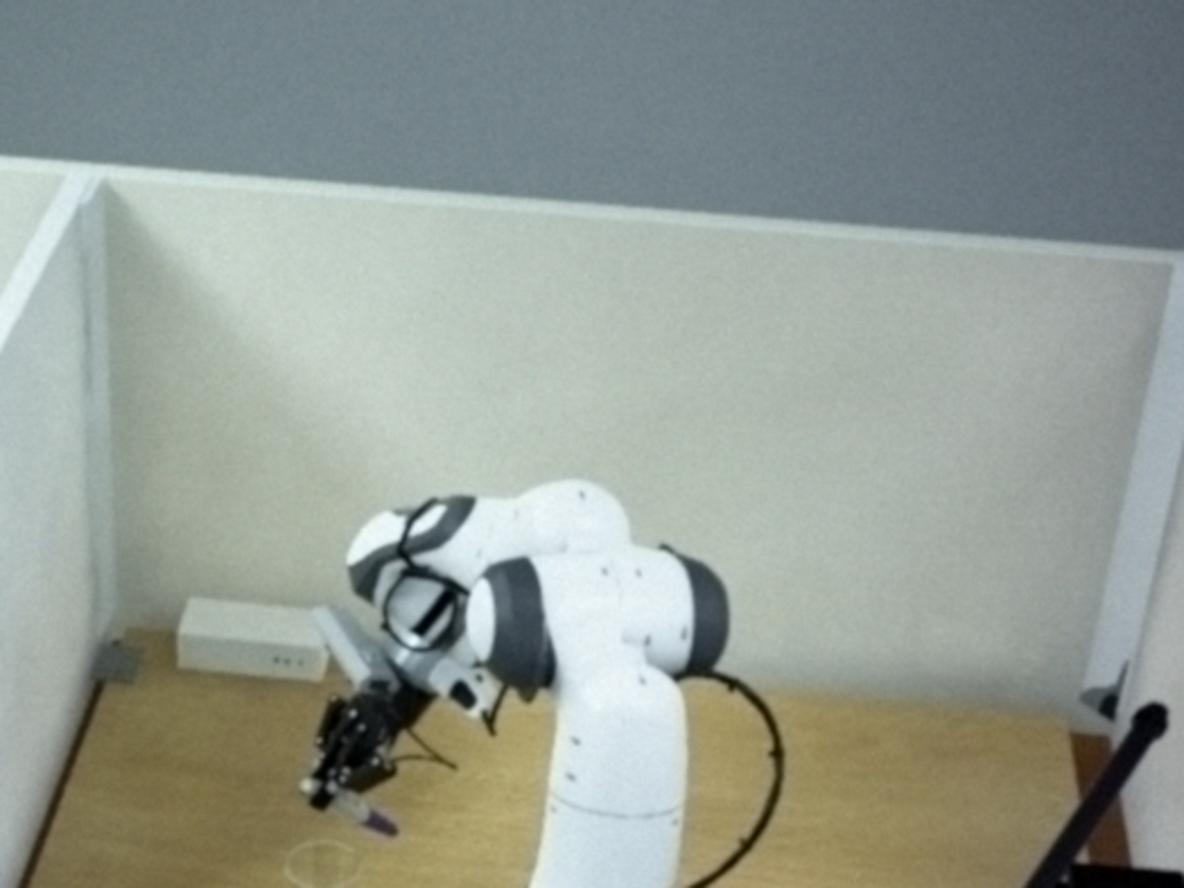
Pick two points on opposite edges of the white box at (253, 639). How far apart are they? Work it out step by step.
Actual span ≈ 9.3 cm
Endpoints: (250, 675), (257, 603)
Span in the image = √((257 - 250)² + (675 - 603)²) = 72 px
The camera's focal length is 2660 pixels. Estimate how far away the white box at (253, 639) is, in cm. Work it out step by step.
Distance = focal length × actual span / span in the image = 2660 × 9.3 / 72 = 343.6 cm
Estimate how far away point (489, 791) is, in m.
3.068
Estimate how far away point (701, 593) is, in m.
2.171
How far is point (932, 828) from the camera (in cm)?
303.7
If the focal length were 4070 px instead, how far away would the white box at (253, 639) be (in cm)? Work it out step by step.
Distance = focal length × actual span / span in the image = 4070 × 9.3 / 72 = 525.7 cm
